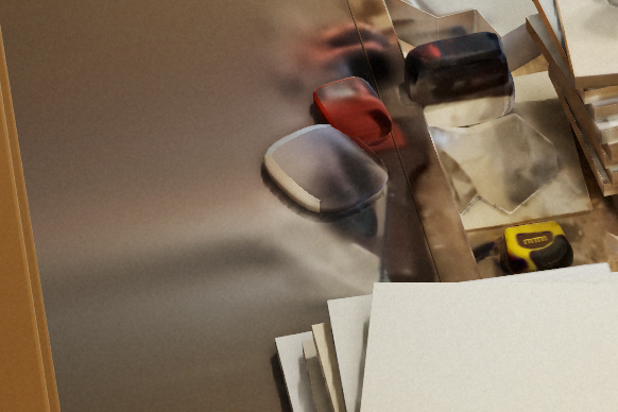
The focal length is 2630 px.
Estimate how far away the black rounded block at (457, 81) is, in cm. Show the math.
Actual size ≈ 12.9 cm
Endpoints: (406, 92), (510, 71)
Apparent size = sqrt((510 - 406)^2 + (92 - 71)^2) = 106 px
Depth = focal length * actual size / apparent size = 2630 * 12.9 / 106 = 320.1 cm
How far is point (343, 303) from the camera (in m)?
2.776
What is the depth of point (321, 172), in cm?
305.2
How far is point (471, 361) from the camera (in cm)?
265.6
